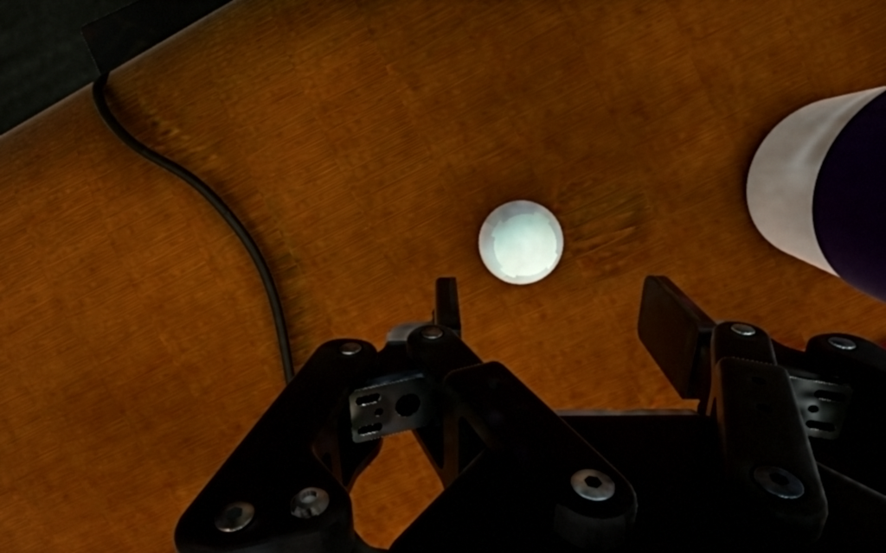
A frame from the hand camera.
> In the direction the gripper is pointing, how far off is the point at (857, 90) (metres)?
about 0.093m
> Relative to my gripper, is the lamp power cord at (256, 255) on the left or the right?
left
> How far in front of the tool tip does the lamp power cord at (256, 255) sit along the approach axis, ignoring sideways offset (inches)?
about 3.2in
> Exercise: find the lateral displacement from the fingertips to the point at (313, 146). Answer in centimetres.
left 9.9cm
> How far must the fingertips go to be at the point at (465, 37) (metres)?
about 0.146m
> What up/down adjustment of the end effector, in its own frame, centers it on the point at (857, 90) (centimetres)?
up 6.1cm
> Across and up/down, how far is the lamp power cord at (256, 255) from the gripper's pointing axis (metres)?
left 0.125m, down 0.014m
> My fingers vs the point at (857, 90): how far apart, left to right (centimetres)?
right 15.0cm
